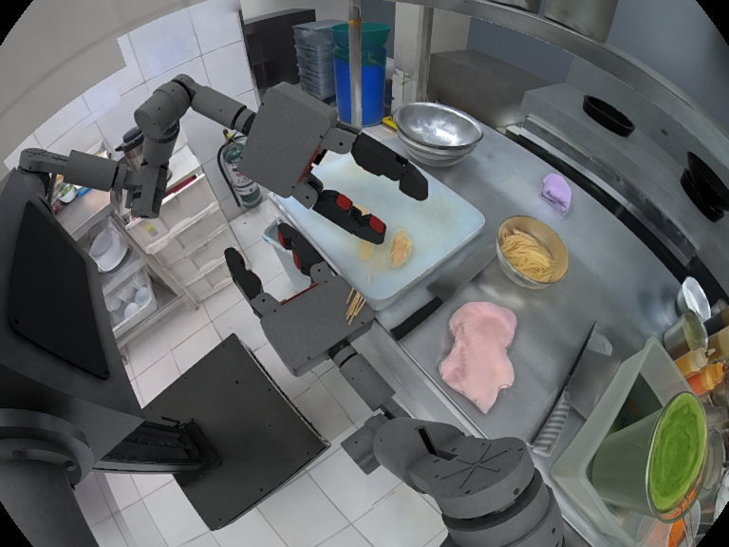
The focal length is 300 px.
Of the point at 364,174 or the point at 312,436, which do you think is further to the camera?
the point at 312,436

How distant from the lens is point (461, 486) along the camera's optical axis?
0.146 metres

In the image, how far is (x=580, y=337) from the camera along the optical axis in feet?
1.625

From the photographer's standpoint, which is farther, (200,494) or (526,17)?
(200,494)

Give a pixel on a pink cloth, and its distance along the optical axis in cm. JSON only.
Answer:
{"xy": [467, 362], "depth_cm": 45.1}

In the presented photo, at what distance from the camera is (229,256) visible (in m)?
0.554

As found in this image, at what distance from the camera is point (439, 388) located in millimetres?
461

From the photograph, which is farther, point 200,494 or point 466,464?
point 200,494

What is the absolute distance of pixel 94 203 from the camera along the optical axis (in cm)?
77.2

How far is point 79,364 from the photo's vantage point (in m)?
0.188

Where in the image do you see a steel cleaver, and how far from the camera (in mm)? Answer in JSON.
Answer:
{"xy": [588, 375], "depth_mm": 444}

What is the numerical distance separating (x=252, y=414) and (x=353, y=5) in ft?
3.724

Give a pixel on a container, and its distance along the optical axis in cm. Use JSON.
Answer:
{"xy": [664, 417], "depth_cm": 22.6}

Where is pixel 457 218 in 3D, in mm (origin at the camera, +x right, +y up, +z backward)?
(203, 120, -620)

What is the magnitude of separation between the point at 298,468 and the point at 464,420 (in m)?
0.595

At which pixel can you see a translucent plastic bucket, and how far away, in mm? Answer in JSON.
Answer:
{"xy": [614, 471], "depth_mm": 264}

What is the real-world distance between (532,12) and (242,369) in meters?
1.168

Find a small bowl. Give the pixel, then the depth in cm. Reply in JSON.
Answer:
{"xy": [548, 240], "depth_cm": 56.6}

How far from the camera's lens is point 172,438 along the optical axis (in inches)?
27.27

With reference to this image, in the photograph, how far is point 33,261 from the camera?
178 millimetres

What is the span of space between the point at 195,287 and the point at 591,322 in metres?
1.690

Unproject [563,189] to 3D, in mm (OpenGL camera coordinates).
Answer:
(574, 243, -698)
